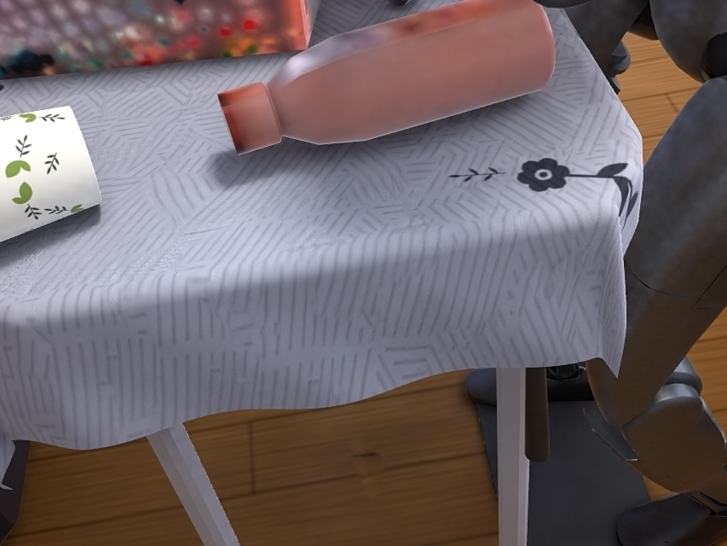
> how far away is the bottle located at (412,52) from the camera in this shot
44.6 centimetres.
> More than 90 centimetres between the camera and the spot at pixel (129,252)? Write 1 for yes and 0 for no.
0
> I need to know: is the spot at pixel (38,520) over 200 centimetres from the camera? Write 1 for yes and 0 for no.
0
> What is the depth value of the spot at pixel (372,235)?
43.1 centimetres.
